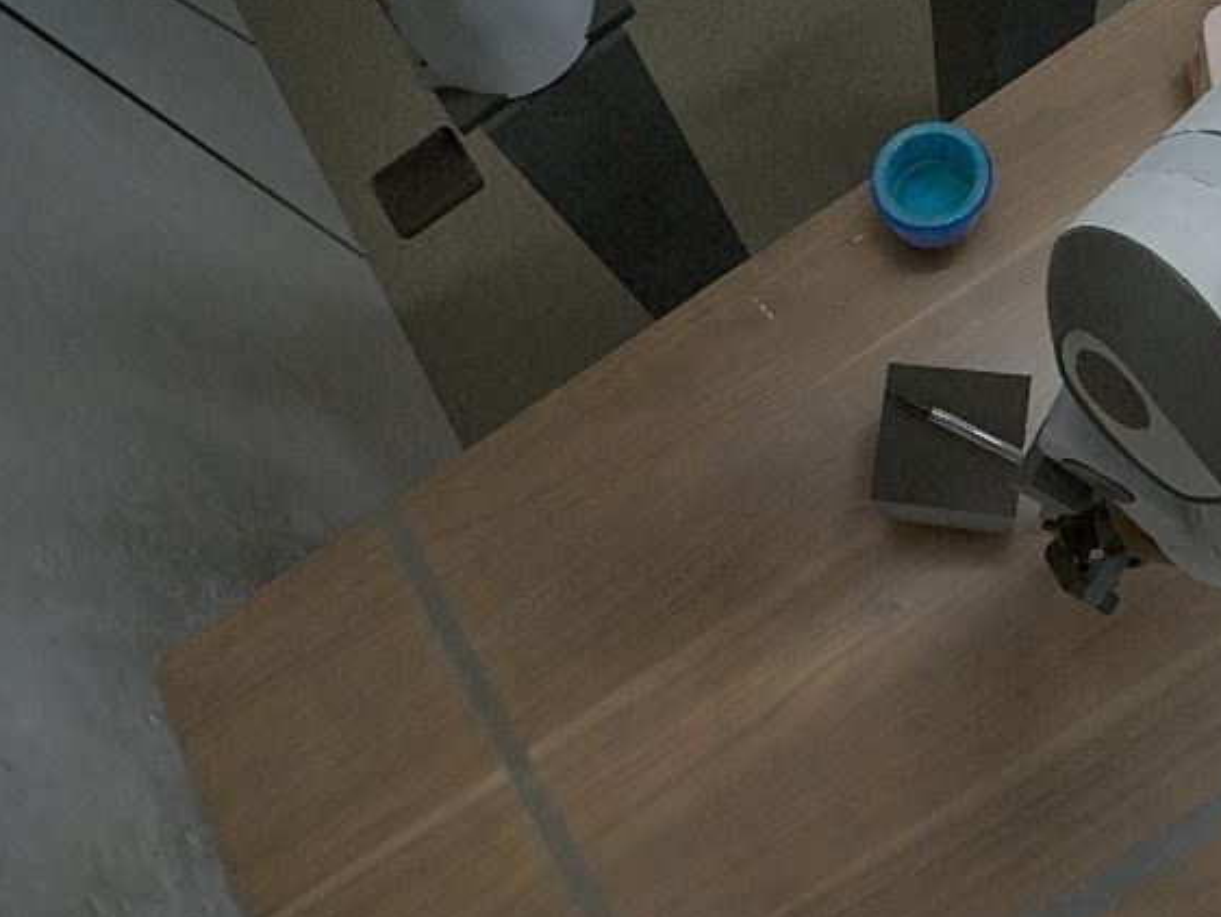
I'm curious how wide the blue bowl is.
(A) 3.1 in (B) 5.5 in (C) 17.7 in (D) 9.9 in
(A)
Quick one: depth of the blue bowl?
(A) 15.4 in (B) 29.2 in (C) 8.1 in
(B)
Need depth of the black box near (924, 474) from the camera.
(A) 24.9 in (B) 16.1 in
(A)
